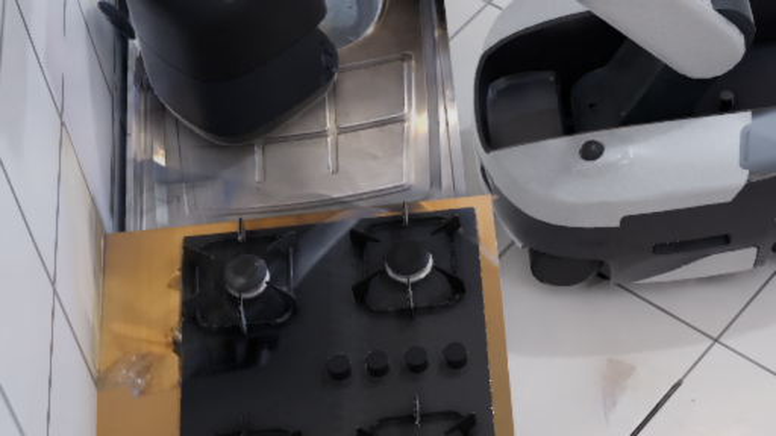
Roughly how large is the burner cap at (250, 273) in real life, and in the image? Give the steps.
Real size: about 6.2 cm
Opposite edges: (224, 273), (266, 273)
Size in the image = 266 - 224 = 42 px
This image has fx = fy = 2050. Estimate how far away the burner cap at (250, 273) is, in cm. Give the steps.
Distance from the camera = focal length * real size / size in the image = 2050 * 6.2 / 42 = 302.6 cm
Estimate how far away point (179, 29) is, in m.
3.09
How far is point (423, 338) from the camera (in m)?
2.91
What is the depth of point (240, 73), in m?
3.15
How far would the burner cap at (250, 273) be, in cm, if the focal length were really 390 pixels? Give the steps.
Distance from the camera = focal length * real size / size in the image = 390 * 6.2 / 42 = 57.6 cm
